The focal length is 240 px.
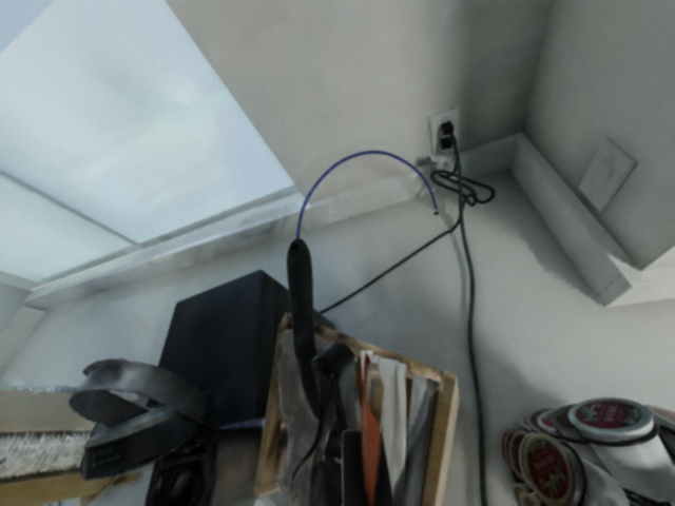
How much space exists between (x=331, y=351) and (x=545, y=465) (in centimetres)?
21.8

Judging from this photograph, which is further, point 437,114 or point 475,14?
point 437,114

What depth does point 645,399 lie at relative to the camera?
0.388 m

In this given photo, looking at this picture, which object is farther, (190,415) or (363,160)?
(363,160)

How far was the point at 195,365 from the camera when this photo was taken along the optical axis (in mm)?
369

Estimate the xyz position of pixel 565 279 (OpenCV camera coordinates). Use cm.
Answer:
(49.0, 5.8, 51.4)

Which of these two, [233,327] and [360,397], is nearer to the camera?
[360,397]

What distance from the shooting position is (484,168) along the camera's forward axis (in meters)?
0.705

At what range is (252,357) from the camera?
0.337 m

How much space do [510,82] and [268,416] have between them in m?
0.786

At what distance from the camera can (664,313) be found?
1.412ft

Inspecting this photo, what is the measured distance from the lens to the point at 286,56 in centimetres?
49.4

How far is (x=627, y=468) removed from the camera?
6.83 inches

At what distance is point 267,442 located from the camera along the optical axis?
252 millimetres

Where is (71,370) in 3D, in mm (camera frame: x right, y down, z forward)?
(-1155, 510, 1040)

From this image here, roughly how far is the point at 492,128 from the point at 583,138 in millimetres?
226

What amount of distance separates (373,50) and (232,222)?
74.6 centimetres
